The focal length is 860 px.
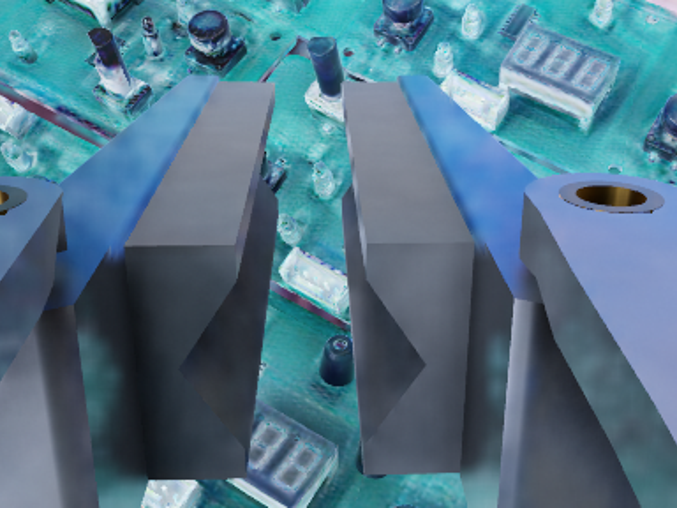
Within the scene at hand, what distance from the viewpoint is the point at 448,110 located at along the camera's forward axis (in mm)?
95

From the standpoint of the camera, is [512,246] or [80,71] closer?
[512,246]

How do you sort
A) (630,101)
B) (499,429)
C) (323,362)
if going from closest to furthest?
1. (499,429)
2. (323,362)
3. (630,101)

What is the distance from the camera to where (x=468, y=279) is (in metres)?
0.06

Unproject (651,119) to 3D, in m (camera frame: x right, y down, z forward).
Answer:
(0.070, -0.030, 0.190)

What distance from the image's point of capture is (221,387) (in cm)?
6.7

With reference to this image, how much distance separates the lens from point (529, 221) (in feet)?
0.16

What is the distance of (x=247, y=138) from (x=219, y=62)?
0.13 metres

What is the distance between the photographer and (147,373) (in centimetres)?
6.2

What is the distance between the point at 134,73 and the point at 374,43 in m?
0.06

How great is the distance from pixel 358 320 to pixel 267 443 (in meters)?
0.07

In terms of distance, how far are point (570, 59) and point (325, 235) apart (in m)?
0.07

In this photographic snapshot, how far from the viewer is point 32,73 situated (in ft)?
0.70

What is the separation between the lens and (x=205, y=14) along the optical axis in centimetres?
20.3

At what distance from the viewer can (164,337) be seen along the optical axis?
0.06m

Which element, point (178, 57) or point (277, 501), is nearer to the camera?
point (277, 501)

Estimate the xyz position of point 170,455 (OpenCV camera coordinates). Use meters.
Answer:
(-0.013, 0.015, 0.065)
